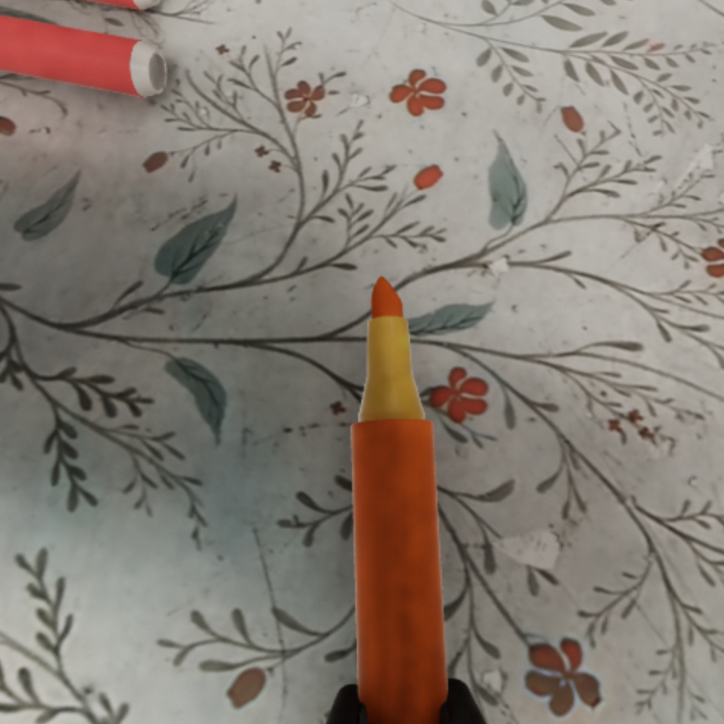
i need the depth for the orange pen near <404, 547>
Answer:
about 8cm
What's the distance to the red pen near <35, 38> from the camera position?
Answer:
about 15cm
How far does the camera sit from point <346, 147>?
Answer:
about 16cm
How far is the orange pen near <404, 547> from the red pen near <35, 38>?
Answer:
about 17cm
Point <584, 208>: less than 10cm from camera? True or false?
Answer:
false
what is distance of point <208, 320> to the camera
Answer:
about 15cm
